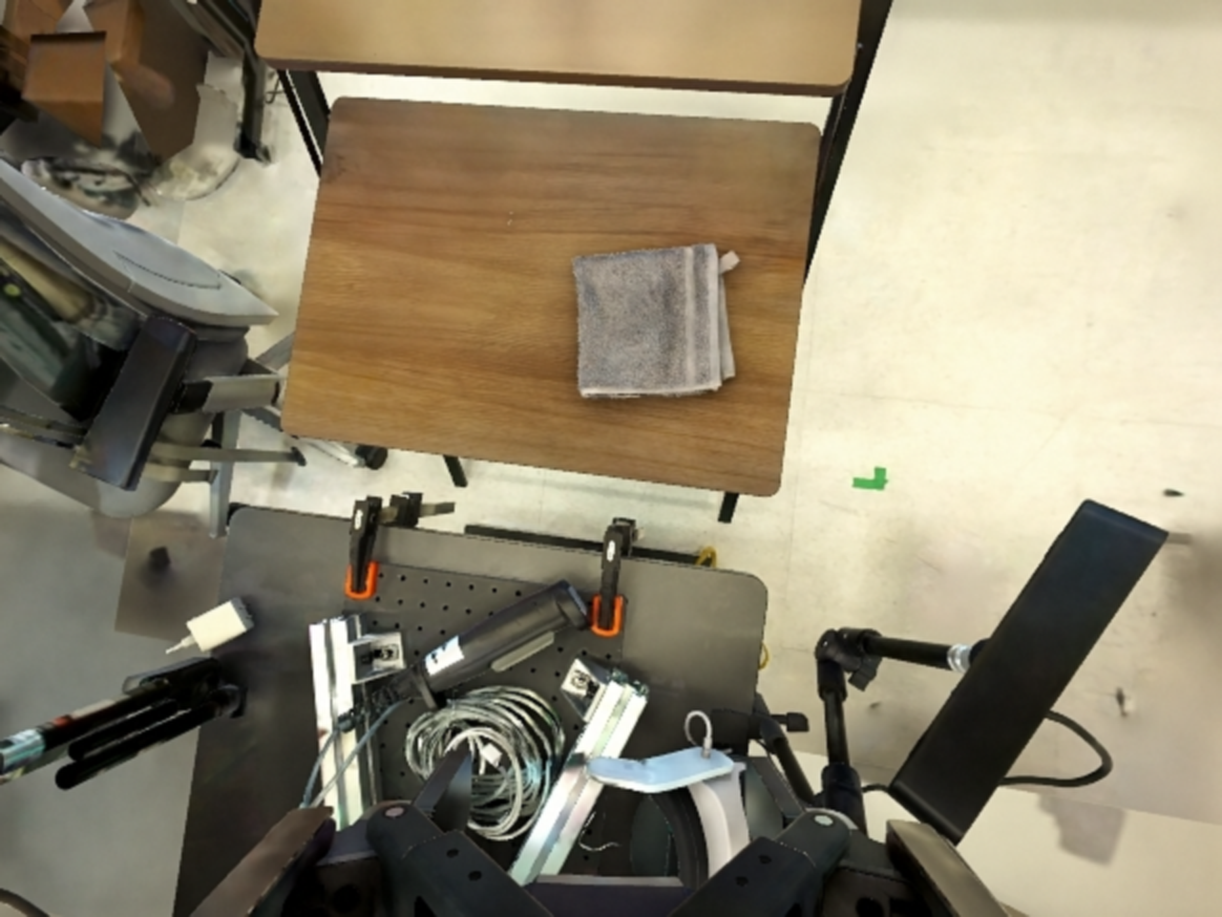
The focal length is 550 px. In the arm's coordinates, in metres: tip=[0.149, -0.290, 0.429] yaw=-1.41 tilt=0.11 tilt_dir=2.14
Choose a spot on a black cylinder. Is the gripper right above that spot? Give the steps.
Black cylinder: at (468, 660)
Going straight down, the gripper lands at: (650, 580)
Error right in the image ≈ -0.171 m
Error up in the image ≈ -0.069 m
Image right, in the arm's axes = (cos(yaw), sin(yaw)) = (cos(-1.41), sin(-1.41)) = (0.160, -0.987)
Image up, in the arm's axes = (-sin(yaw), cos(yaw)) = (0.987, 0.160)
Move = error right × image right + error up × image up = -0.171 × (0.160, -0.987) + (-0.069) × (0.987, 0.160) = (-0.095, 0.158) m
Target = tip + move = (0.149, -0.290) + (-0.095, 0.158) = (0.054, -0.132) m
Distance to move = √((-0.095)² + 0.158²) = 0.184 m
Lined up (within 0.02 m)? 0.184 ≥ 0.02, so no
